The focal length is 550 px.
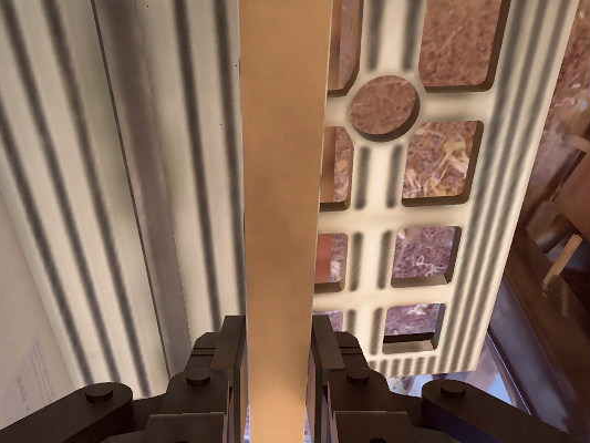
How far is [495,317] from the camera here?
3.741 ft

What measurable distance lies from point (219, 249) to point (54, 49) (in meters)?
0.12

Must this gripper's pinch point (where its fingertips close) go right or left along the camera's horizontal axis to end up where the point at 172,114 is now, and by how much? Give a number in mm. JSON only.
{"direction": "left", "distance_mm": 50}

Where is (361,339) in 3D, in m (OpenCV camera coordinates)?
(0.042, 0.074, 0.343)

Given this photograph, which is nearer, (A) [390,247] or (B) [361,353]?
(B) [361,353]

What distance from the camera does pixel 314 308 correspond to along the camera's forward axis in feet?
1.06

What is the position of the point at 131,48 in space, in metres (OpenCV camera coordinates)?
(-0.070, -0.074, 0.234)

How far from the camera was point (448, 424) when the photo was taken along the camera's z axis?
10.0 cm

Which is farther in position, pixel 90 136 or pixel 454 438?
pixel 90 136

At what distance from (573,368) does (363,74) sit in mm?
863

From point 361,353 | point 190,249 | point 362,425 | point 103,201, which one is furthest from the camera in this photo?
point 190,249

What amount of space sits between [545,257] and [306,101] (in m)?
1.26

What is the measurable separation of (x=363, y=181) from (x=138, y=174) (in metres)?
0.11

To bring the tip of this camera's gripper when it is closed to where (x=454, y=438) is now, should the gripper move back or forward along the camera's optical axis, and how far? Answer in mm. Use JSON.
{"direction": "back", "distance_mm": 51}

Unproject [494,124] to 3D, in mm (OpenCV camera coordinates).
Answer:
(97, -47, 265)

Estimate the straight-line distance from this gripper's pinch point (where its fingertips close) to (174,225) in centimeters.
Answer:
14.7

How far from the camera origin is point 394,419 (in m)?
0.09

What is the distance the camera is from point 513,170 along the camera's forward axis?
11.07 inches

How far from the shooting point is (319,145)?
10.1cm

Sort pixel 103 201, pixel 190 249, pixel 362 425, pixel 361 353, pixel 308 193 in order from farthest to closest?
pixel 190 249, pixel 103 201, pixel 361 353, pixel 308 193, pixel 362 425

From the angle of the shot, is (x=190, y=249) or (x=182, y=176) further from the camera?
(x=190, y=249)

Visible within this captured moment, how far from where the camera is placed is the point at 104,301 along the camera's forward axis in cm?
30.6

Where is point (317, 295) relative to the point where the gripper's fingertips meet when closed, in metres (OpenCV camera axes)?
(0.018, 0.005, 0.168)

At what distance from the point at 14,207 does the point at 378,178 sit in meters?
0.18

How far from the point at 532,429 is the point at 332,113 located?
0.599ft

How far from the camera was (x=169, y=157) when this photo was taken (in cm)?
25.9

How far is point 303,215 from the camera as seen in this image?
11.0cm
